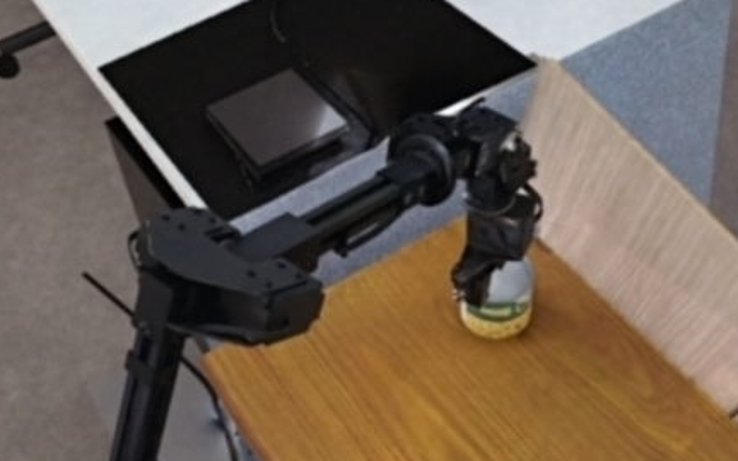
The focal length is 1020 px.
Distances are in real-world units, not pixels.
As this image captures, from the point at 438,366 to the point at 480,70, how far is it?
1.320ft

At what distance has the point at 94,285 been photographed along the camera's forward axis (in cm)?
194.2

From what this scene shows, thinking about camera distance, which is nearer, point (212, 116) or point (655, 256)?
point (655, 256)

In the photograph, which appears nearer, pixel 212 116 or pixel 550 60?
pixel 550 60

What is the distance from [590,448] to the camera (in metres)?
0.85

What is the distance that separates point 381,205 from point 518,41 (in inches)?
23.96

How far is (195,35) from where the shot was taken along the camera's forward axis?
1.25 m

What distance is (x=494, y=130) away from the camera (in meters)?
0.71

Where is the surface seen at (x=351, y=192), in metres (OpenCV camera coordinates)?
(-0.011, -0.024, 0.645)

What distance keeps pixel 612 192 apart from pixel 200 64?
56.1 cm

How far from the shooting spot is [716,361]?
2.766 feet

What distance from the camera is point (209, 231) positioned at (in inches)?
22.17

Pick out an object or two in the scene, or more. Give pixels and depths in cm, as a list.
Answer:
- dark grey square box (277, 145): 108.5 cm
- corn can (516, 315): 91.2 cm

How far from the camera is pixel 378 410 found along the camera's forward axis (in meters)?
0.89

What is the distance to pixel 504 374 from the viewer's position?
0.91 metres

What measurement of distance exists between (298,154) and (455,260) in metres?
0.21

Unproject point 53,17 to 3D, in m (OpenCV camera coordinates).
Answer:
(-0.403, -0.271, 1.306)
